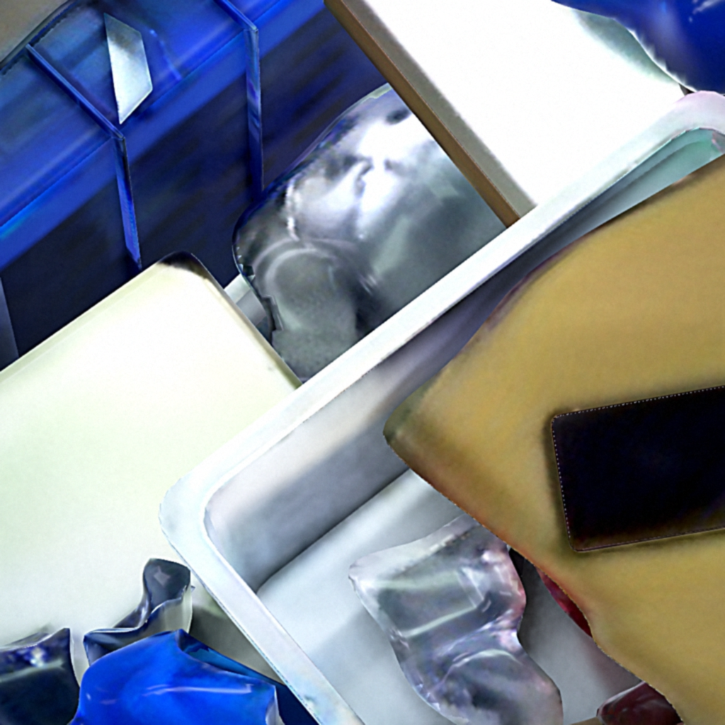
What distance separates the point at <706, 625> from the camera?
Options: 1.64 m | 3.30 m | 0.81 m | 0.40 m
1.64 m
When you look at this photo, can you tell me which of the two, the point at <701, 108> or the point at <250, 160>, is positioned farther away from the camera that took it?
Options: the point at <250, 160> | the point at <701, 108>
the point at <250, 160>
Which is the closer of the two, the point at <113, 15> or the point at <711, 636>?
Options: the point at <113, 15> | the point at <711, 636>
the point at <711, 636>
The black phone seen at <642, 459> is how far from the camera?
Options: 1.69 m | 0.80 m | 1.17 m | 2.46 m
1.69 m
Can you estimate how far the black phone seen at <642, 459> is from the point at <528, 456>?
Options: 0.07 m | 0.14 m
0.07 m
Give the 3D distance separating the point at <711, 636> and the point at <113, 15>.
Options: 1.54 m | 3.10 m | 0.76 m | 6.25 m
0.76 m
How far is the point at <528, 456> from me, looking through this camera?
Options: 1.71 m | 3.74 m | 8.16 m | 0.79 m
1.71 m
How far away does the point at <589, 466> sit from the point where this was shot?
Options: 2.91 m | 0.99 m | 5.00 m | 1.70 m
1.70 m
